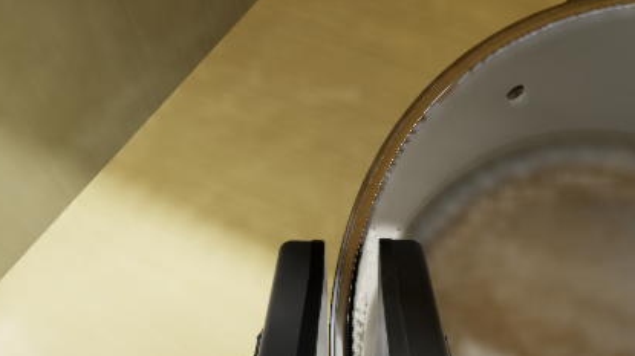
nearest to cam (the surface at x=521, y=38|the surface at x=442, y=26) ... surface at x=521, y=38
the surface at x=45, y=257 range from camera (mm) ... 207
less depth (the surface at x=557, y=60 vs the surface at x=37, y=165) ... surface at x=557, y=60
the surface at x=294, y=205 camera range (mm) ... 214
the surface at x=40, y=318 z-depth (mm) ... 194
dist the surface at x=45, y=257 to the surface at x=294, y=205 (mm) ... 88
